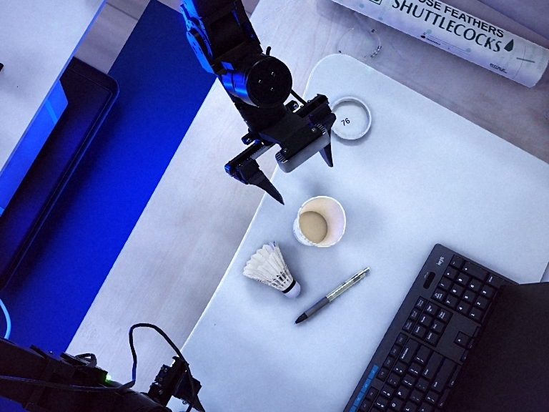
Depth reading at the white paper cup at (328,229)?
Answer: 1.23 m, roughly.
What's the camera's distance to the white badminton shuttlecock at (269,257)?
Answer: Looks like 1.17 m.
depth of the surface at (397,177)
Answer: About 1.27 m from the camera.
